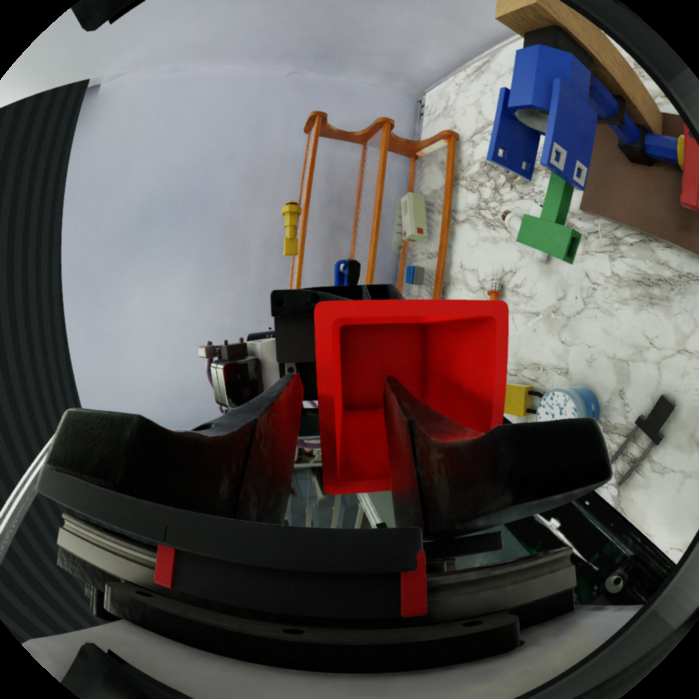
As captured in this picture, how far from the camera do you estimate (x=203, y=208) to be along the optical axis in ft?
2.021

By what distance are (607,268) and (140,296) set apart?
0.920 meters

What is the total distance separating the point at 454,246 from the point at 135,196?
2.464ft

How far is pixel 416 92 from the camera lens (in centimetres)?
63.3

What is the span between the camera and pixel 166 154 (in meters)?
0.533

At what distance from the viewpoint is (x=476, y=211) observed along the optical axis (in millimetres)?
498

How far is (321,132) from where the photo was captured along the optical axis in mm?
570

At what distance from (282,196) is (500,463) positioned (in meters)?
0.765

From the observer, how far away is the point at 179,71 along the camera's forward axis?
0.447m

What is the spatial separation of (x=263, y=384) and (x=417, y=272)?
0.465 m

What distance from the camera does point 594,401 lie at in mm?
274

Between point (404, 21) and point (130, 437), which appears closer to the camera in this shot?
point (130, 437)

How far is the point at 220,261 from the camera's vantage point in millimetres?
676

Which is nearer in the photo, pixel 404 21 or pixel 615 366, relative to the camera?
pixel 615 366

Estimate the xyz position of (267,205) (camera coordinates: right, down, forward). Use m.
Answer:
(-0.199, -0.349, 0.662)

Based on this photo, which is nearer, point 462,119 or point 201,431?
point 201,431

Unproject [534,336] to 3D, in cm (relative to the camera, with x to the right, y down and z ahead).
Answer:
(26.9, -1.8, 38.6)
